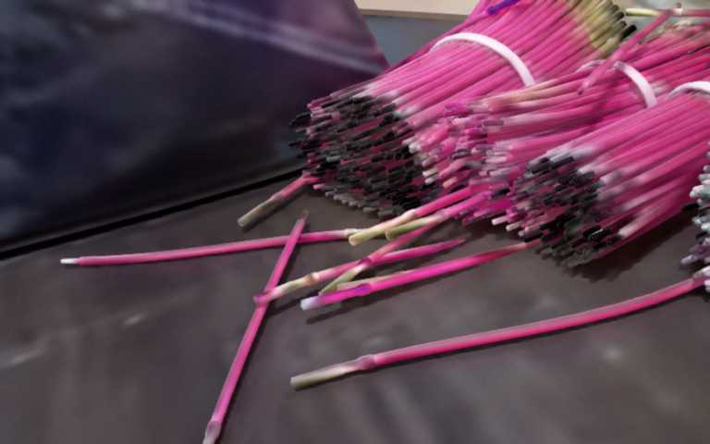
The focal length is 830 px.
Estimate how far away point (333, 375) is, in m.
0.159
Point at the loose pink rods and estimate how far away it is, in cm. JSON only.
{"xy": [360, 287], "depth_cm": 17.9}
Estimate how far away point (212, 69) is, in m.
0.219
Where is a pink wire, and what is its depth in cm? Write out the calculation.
Pixel: (340, 368)
Edge pixels: (290, 383), (700, 285)
Size in pixels = √((700 - 290)² + (383 - 285)²) = 422 px
True size ≈ 8.3 cm
Depth = focal length × true size / size in pixels = 830 × 8.3 / 422 = 16.3 cm
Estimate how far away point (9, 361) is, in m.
0.182
